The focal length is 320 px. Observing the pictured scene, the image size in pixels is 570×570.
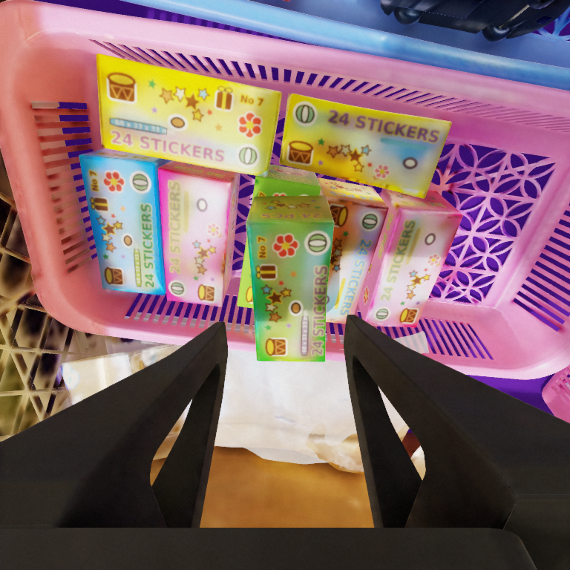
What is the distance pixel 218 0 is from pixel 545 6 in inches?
4.45

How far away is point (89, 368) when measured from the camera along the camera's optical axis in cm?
16.9

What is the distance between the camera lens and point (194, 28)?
0.335 ft

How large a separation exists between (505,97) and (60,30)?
0.492 feet

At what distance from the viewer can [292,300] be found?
128mm

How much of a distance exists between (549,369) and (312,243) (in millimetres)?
161

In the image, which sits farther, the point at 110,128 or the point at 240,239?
the point at 240,239

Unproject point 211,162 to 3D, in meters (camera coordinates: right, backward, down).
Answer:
(-0.030, -0.132, -0.051)

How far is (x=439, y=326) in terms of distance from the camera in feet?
0.654

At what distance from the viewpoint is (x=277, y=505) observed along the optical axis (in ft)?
0.683

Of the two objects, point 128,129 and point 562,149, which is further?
point 562,149

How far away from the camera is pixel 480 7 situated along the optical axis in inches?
4.75

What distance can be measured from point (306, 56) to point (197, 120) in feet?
0.153

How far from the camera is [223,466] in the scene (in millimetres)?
225

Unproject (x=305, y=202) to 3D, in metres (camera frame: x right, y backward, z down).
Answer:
(0.008, -0.131, -0.034)

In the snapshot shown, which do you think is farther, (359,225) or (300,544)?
(359,225)

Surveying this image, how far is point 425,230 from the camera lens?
0.146 meters
